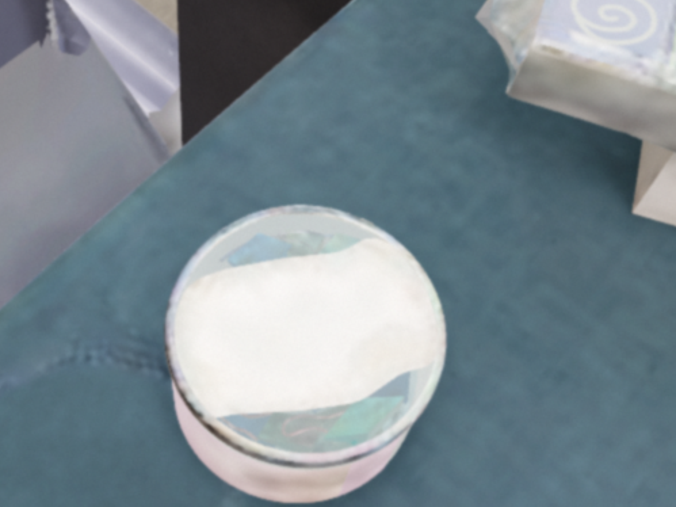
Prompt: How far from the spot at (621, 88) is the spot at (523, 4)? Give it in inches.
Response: 2.1

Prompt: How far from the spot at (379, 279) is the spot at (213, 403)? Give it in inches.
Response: 3.1

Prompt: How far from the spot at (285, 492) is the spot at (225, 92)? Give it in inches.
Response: 15.6

